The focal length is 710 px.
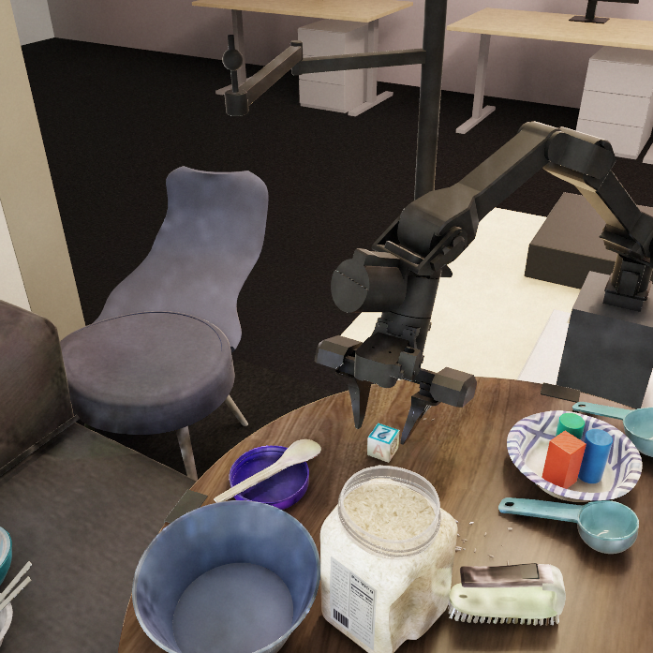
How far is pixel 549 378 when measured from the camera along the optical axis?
1322mm

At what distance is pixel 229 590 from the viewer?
2.346ft

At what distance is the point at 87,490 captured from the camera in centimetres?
168.1

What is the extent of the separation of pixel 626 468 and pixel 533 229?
1.229 meters

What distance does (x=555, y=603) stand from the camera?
66.6 centimetres

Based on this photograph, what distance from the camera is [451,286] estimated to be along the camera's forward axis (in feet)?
5.593

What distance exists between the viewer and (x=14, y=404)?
67.25 inches

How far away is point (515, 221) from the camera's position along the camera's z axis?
198.9 cm

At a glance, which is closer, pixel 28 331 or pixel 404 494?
pixel 404 494

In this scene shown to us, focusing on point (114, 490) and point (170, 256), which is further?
point (170, 256)

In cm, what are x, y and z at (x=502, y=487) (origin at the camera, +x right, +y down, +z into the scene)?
(20.6, 18.8, 83.2)

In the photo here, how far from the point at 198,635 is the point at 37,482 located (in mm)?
1179

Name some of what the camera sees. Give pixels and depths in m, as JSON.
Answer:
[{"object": "small teal measuring cup", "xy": [619, 524], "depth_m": 0.770}, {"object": "blue bowl", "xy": [264, 561], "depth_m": 0.737}, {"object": "brush", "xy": [530, 594], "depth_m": 0.684}, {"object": "blue block", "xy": [597, 443], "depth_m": 0.801}, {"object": "wooden spoon", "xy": [298, 447], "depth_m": 0.867}, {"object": "large clear jar", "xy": [387, 559], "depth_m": 0.595}]

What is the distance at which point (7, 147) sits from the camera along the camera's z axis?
81.71 inches

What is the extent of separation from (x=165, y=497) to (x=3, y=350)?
503 millimetres

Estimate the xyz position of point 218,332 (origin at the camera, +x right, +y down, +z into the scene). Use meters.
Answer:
(-0.340, 0.018, 2.245)

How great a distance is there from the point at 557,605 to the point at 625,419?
0.309m
